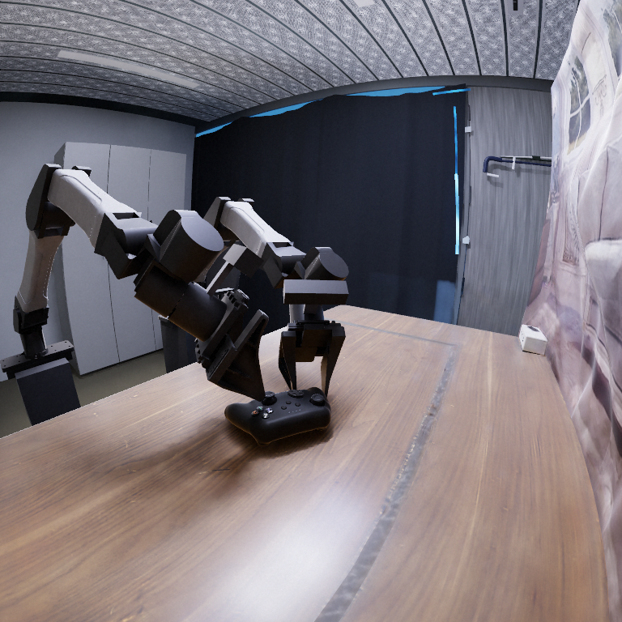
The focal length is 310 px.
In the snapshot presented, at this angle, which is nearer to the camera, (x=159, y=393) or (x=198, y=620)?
(x=198, y=620)

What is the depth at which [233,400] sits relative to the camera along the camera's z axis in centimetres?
49.3

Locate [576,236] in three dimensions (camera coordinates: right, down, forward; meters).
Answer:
(0.618, -0.174, 0.526)

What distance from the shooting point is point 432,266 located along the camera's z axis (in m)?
2.04

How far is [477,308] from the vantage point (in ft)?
6.49

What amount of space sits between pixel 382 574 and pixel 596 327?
55.3 centimetres

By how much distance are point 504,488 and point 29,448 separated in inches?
24.96

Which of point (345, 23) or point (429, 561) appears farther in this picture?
point (345, 23)

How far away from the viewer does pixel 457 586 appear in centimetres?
17.5

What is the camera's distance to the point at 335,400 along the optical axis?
51.0cm

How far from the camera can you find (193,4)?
0.98m

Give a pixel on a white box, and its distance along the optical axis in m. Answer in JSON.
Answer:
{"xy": [530, 342], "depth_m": 0.715}

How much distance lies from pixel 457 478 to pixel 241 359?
0.31 meters

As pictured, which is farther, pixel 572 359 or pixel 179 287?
pixel 572 359

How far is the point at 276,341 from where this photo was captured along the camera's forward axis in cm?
77.6

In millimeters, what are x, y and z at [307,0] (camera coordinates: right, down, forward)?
(-19, -1591, 1030)

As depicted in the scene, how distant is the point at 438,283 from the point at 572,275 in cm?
148.1

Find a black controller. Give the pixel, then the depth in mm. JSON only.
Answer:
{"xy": [273, 423], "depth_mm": 371}

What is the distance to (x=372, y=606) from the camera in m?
0.17
